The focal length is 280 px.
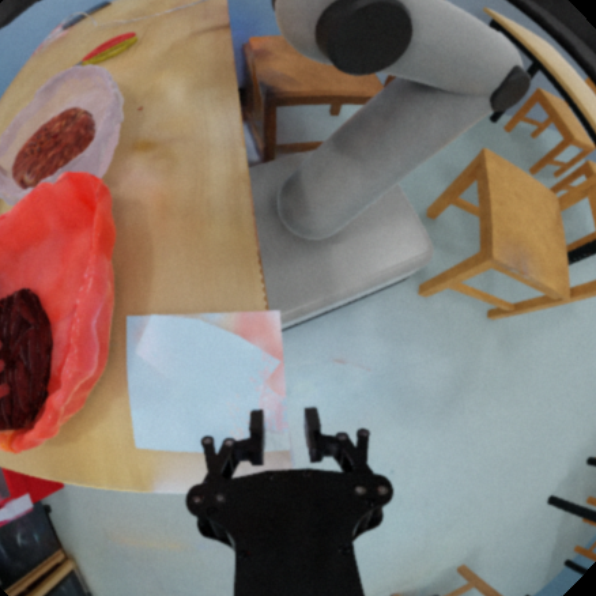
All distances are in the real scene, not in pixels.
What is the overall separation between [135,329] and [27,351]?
0.12 meters

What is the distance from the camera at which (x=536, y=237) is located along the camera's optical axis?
0.62 metres

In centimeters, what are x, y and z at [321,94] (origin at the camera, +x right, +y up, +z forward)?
(7.7, 59.8, 67.7)

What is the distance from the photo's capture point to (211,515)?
87mm

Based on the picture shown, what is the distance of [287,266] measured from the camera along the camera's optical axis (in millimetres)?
712

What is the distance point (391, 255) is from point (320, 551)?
0.74 metres

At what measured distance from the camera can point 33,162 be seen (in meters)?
0.21

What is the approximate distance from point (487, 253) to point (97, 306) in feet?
2.60

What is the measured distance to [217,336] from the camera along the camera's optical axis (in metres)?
0.21

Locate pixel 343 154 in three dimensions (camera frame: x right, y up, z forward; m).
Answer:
(0.089, 0.273, 0.485)

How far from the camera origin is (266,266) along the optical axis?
70.8 cm

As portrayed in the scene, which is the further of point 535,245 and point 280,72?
point 280,72

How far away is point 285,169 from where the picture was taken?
77.4cm

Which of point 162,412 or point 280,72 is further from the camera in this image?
point 280,72

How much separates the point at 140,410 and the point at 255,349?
0.359 ft

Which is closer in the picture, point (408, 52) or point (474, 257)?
point (408, 52)

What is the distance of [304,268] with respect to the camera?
2.344 feet
